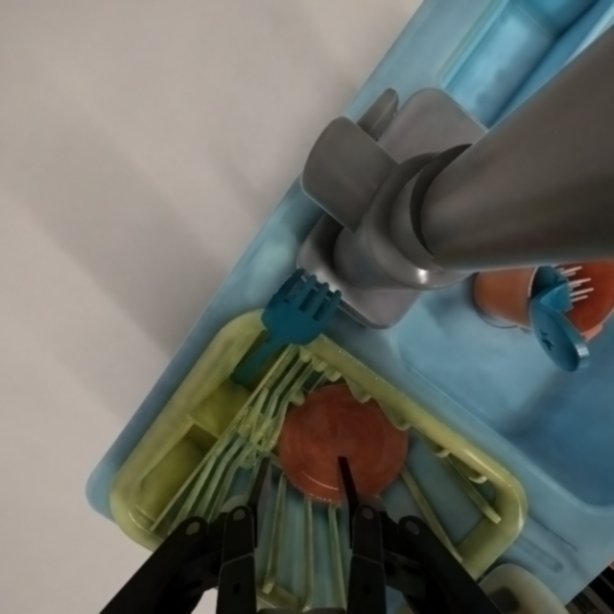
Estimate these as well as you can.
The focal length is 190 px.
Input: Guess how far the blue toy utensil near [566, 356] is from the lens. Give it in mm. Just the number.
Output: 81
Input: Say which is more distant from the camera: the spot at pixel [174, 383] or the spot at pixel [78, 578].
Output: spot at pixel [78, 578]
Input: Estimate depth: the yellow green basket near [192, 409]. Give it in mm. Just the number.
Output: 95
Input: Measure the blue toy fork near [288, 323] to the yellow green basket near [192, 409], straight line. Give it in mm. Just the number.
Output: 68
